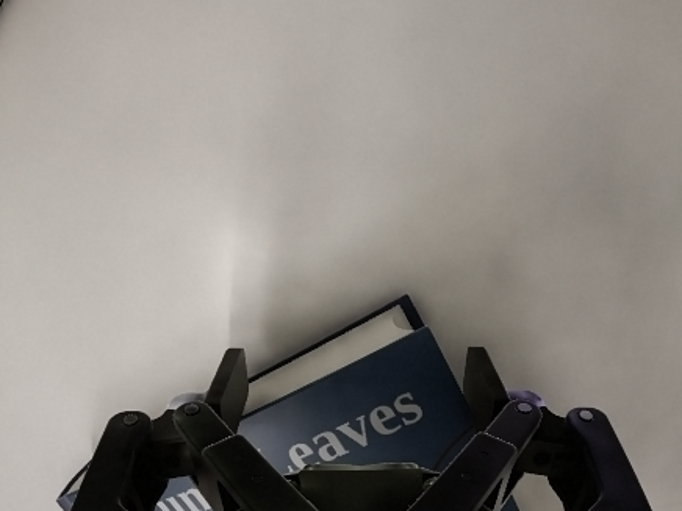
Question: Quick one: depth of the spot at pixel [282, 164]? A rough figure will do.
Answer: Roughly 8 in from the viewpoint.

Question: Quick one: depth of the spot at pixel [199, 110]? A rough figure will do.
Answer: Roughly 7 in from the viewpoint.

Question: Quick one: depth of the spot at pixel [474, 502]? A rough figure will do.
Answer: Roughly 3 in from the viewpoint.

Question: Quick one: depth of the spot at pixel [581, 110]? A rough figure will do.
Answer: Roughly 7 in from the viewpoint.

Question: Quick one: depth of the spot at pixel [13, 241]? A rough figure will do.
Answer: Roughly 8 in from the viewpoint.

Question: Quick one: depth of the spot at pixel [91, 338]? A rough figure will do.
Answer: Roughly 8 in from the viewpoint.

